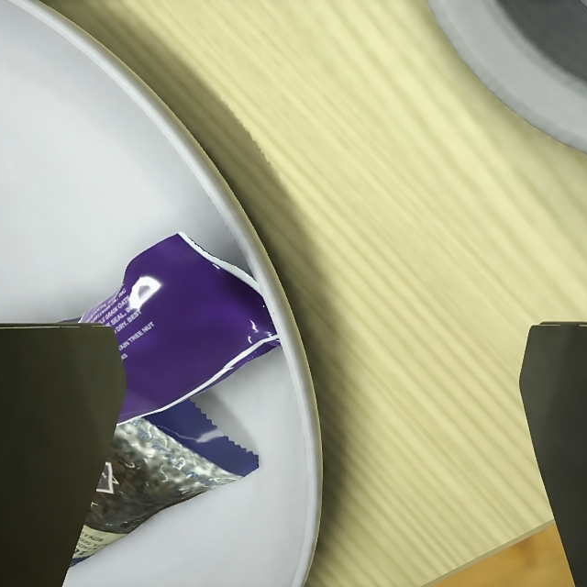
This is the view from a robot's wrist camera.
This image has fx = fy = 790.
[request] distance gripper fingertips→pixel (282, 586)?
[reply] Approx. 6.3 in
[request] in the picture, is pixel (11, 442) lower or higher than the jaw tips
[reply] Lower
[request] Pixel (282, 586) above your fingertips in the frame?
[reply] No
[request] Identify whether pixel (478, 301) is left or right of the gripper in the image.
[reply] Right
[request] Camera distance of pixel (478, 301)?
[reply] Approx. 7.6 in
